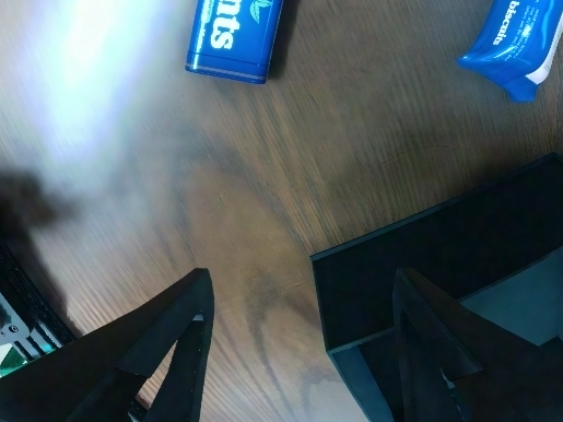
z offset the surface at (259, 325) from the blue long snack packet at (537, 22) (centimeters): 12.9
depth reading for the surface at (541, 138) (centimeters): 20.9
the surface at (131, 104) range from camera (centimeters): 20.1
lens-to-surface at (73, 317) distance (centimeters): 27.0
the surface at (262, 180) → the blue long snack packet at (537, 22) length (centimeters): 17.0
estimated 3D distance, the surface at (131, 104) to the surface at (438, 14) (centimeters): 17.8
